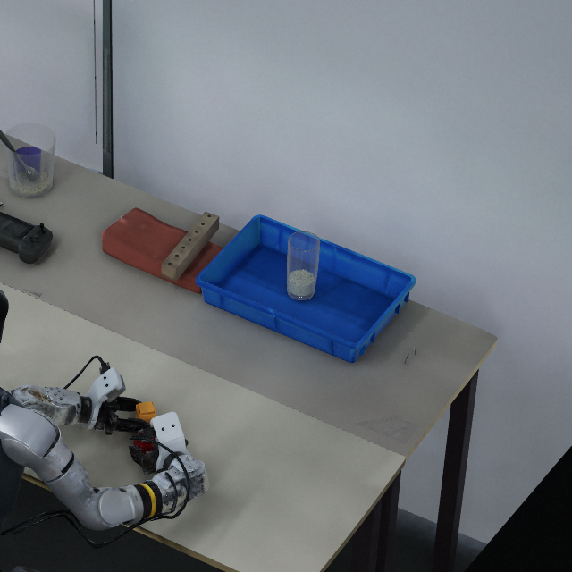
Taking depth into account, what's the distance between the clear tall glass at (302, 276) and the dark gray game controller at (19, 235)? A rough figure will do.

0.6 m

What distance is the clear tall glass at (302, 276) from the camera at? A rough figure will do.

4.4 m

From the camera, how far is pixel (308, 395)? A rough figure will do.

4.2 m

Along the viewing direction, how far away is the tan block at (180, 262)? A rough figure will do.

4.4 m

